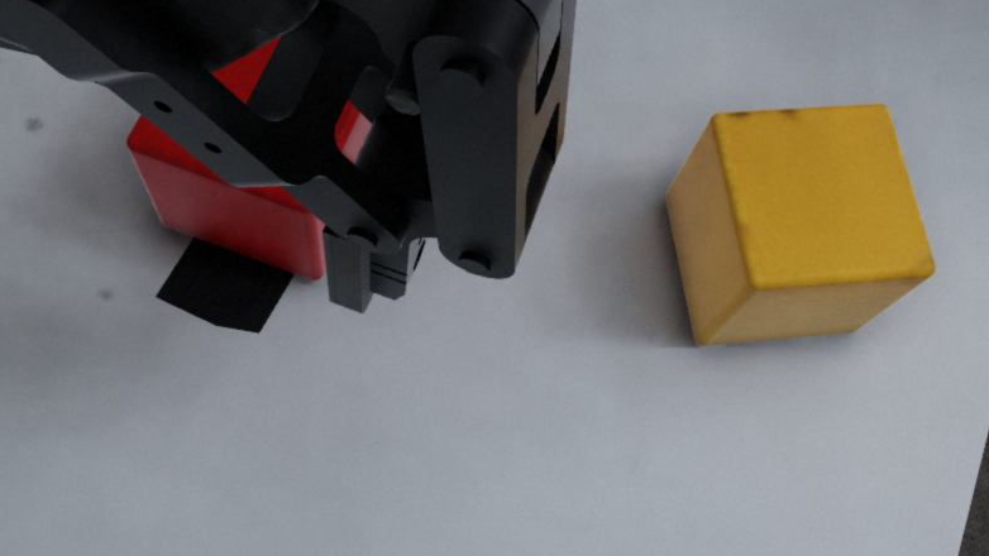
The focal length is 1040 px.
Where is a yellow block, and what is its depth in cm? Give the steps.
Position in the image: (769, 205)
Endpoints: (672, 233), (919, 211)
Size in the image = sqrt((919 - 672)**2 + (233 - 211)**2) = 248 px
True size ~ 6.4 cm
Depth = focal length * true size / size in the image = 1040 * 6.4 / 248 = 26.8 cm
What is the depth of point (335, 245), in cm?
17.2
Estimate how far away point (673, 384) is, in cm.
27.8
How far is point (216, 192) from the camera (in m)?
0.24
